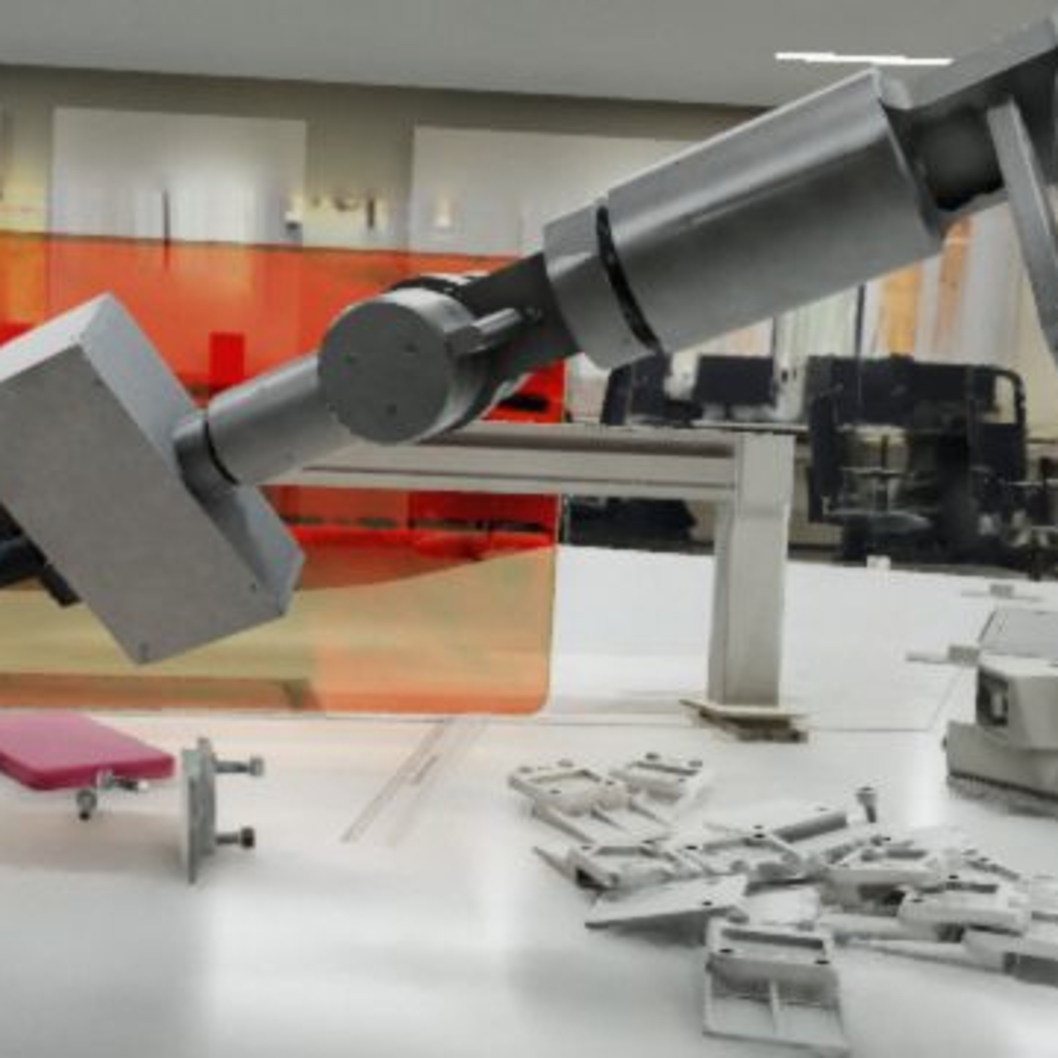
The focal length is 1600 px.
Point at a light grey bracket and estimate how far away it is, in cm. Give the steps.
Pixel: (753, 985)
Opposite edges: (703, 977), (843, 986)
Apparent size = sqrt((843 - 703)^2 + (986 - 977)^2) = 140 px
Actual size: about 4.7 cm
Depth = focal length * actual size / apparent size = 1600 * 4.7 / 140 = 53.7 cm
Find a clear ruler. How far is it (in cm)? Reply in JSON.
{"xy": [433, 759], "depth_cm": 90.7}
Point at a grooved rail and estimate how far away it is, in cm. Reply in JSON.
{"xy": [1009, 777], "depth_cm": 85.8}
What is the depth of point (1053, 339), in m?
0.384
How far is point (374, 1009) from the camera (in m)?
0.539
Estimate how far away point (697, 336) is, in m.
0.523
